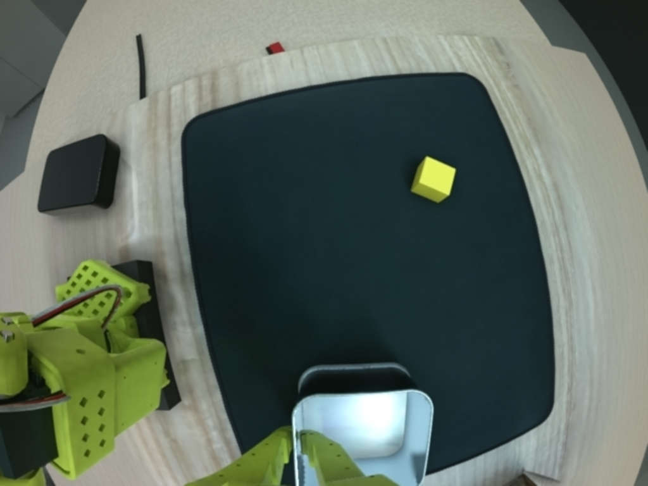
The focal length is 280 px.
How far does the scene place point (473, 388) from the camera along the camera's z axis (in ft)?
0.506

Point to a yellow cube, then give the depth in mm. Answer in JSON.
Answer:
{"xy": [442, 175], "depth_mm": 153}

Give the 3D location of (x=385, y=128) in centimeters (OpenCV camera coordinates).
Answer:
(4.0, -7.6, 17.6)

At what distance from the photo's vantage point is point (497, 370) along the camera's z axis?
0.509 feet

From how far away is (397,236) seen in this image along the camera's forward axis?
16.7cm

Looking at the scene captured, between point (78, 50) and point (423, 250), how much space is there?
1.852 feet

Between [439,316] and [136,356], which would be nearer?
[136,356]

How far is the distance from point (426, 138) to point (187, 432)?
10.47 inches

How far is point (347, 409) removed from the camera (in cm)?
14.0

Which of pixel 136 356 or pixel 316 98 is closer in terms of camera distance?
pixel 136 356

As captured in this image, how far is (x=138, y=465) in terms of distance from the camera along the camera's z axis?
0.152 metres

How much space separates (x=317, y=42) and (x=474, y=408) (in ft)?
1.136

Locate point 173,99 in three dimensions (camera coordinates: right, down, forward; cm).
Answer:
(-12.1, -11.5, 18.7)

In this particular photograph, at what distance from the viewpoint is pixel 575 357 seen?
156 millimetres

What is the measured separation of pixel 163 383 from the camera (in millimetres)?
143

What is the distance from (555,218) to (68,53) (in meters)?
0.687

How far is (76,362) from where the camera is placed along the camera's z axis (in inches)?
2.47

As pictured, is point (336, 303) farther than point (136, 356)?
Yes
